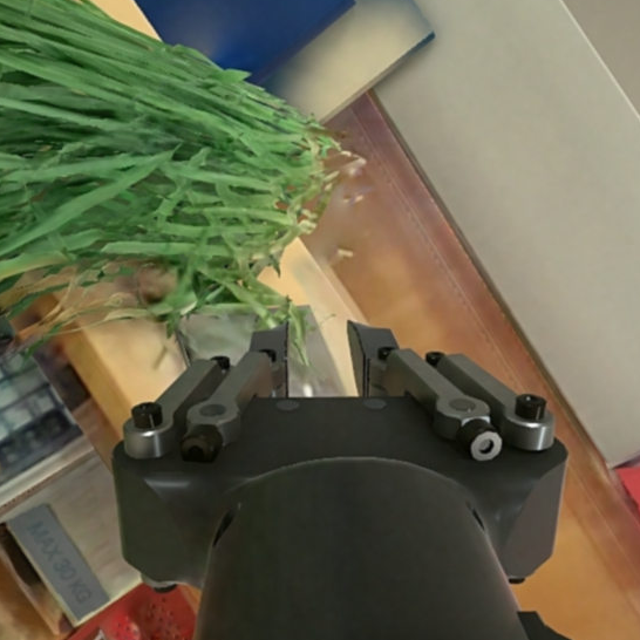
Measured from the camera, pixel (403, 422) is 14 cm away.
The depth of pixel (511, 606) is 8 cm.
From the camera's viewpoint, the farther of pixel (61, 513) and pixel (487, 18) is pixel (487, 18).
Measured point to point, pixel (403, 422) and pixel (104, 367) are 19 cm apart.
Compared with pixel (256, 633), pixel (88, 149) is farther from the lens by 20 cm.
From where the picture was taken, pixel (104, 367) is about 28 cm away.
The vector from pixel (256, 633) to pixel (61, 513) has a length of 39 cm.
